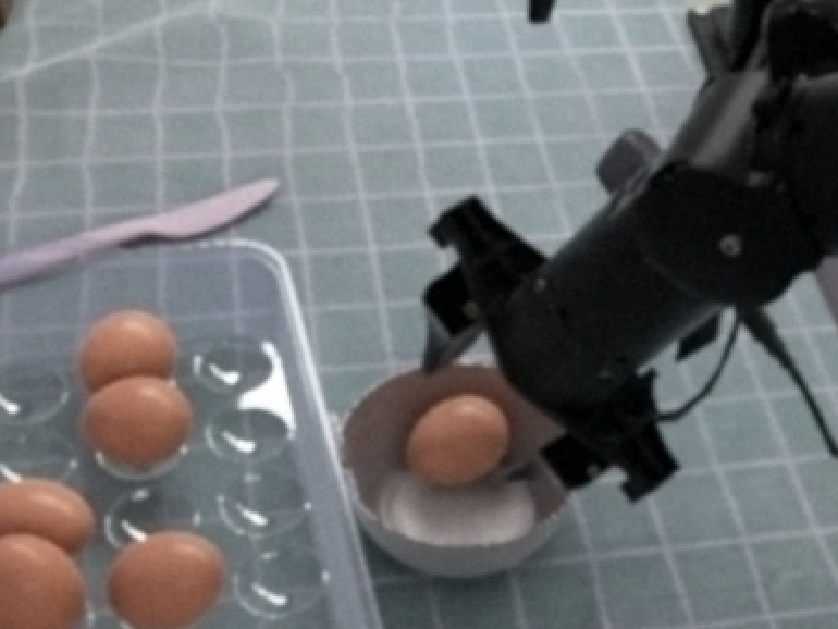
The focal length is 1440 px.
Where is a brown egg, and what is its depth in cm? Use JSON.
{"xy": [462, 453], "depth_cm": 69.9}
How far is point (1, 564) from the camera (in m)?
0.596
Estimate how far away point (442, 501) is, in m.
0.716
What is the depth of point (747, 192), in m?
0.446
